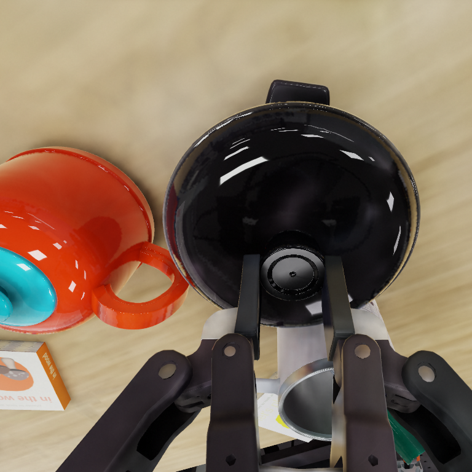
the white book seen at (x=16, y=377) side relative to gripper (left/right): left
finger-to-red teapot seen at (x=88, y=249) gap (centimeters): 11.4
